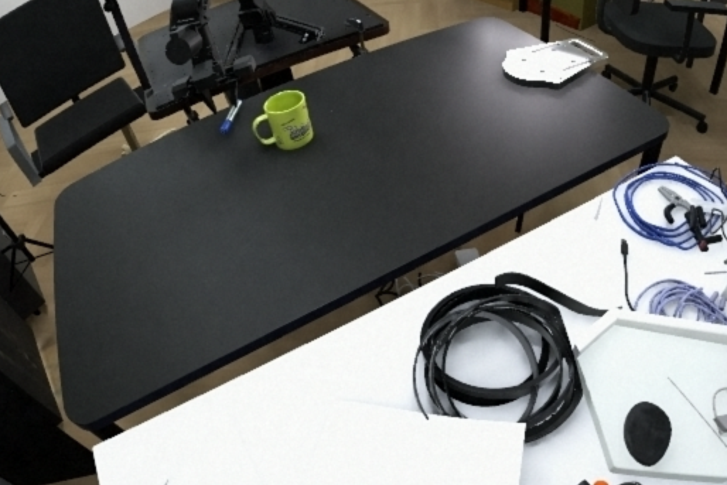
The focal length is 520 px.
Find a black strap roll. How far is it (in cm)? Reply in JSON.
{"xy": [434, 341], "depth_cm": 71.5}
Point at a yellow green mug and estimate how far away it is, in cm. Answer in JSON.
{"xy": [285, 119], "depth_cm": 97.6}
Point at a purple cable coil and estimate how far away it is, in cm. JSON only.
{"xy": [699, 294], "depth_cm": 74.4}
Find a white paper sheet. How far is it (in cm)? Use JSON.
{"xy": [453, 471], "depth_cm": 57.6}
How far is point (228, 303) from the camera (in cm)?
78.7
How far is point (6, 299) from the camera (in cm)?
156.6
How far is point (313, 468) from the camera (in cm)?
62.6
